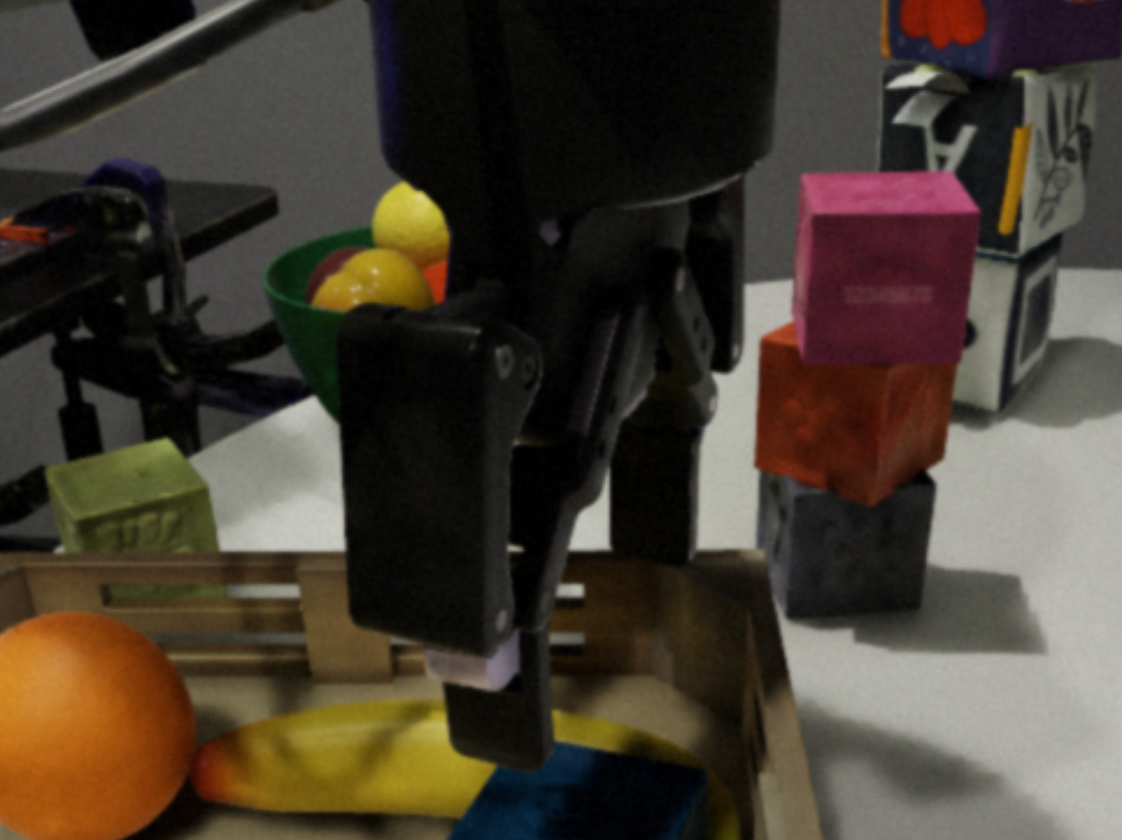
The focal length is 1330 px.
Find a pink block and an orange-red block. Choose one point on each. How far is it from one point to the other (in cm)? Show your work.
Pink block: at (860, 233), depth: about 44.0 cm
Orange-red block: at (825, 406), depth: about 48.2 cm
Offset in the image plane: about 5.1 cm
Depth offset = 48.2 - 44.0 = 4.2 cm
Distance = sqrt(offset in the image plane^2 + depth offset^2) = sqrt(5.1^2 + 4.2^2) = 6.6 cm
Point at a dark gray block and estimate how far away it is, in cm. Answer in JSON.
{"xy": [829, 571], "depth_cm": 51.1}
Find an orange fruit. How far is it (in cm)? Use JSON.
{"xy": [89, 750], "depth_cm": 37.9}
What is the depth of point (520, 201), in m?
0.228
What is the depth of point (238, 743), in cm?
40.8
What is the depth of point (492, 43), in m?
0.216
